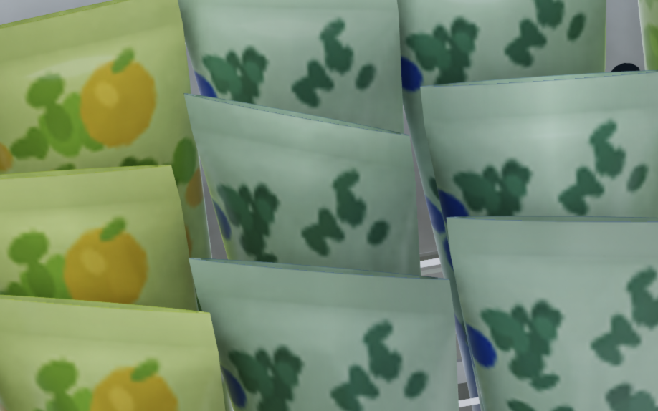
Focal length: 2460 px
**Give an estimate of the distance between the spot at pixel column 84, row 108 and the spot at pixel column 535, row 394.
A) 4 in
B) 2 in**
A)

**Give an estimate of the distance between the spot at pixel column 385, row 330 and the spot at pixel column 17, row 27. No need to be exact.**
3 in

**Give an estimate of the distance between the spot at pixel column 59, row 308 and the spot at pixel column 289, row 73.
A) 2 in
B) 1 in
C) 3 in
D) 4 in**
C)

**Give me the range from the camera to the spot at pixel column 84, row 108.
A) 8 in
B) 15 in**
B)

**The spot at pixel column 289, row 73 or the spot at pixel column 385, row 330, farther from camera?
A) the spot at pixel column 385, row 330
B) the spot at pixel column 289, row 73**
B)

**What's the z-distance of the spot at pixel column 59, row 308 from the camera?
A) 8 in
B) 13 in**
B)

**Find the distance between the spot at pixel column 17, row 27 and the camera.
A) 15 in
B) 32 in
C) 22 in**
A)

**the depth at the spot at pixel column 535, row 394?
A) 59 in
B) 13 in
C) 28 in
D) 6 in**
B)

